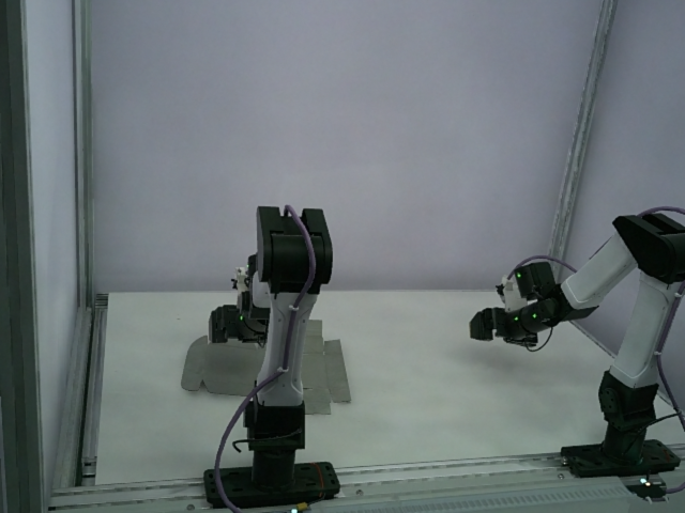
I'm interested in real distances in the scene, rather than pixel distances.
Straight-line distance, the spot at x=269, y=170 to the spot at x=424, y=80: 0.43 meters.
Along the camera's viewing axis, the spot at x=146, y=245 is 1.78 meters out.
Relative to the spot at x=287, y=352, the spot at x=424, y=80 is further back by 0.79 meters.
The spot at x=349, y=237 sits 1.91 meters from the camera.
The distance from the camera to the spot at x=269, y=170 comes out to 1.79 meters.
